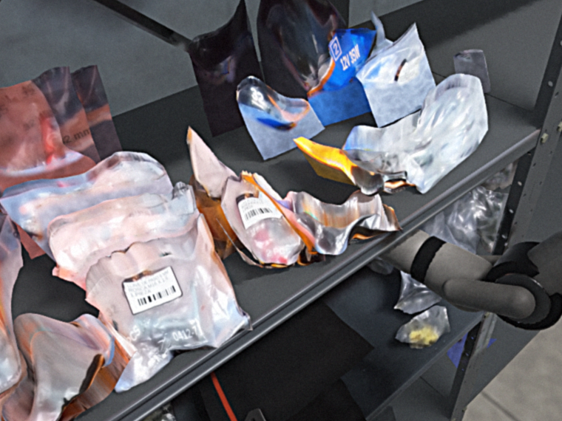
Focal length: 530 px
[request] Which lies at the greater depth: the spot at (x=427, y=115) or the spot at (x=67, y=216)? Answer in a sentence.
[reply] In this photo, of the spot at (x=427, y=115) and the spot at (x=67, y=216), the more distant one is the spot at (x=427, y=115).
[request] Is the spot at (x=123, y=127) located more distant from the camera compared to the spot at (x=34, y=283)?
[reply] yep
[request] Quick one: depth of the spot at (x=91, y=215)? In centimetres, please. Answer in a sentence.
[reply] The estimated depth of the spot at (x=91, y=215) from the camera is 47 cm.
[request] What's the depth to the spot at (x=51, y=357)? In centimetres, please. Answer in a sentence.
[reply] The spot at (x=51, y=357) has a depth from the camera of 39 cm.
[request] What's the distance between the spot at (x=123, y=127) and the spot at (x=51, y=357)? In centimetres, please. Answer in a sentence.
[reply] The actual distance between the spot at (x=123, y=127) and the spot at (x=51, y=357) is close to 41 cm.
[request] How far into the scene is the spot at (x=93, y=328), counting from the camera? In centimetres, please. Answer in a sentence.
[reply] Seen from the camera, the spot at (x=93, y=328) lies at a depth of 41 cm.
